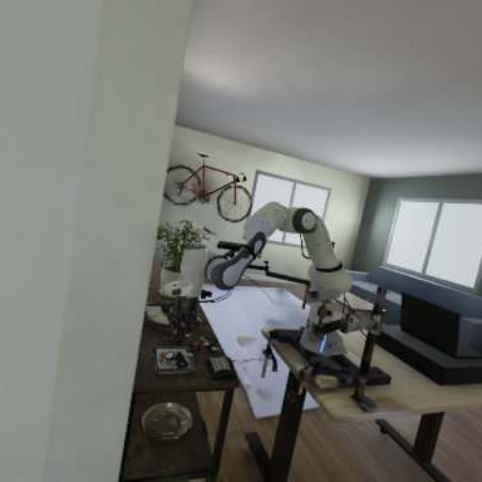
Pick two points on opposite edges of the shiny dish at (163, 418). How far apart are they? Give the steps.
Actual size ≈ 20.1 cm
Opposite edges: (142, 422), (192, 422)
Size in pixels = 192 − 142 = 50 px
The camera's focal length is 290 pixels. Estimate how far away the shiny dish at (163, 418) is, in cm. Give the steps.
Depth = focal length × actual size ÷ size in pixels = 290 × 20.1 ÷ 50 = 116.6 cm
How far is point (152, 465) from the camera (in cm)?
100.4
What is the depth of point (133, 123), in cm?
47.2
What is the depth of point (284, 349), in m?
1.397
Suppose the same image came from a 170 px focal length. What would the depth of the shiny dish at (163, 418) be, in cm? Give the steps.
Depth = focal length × actual size ÷ size in pixels = 170 × 20.1 ÷ 50 = 68.3 cm
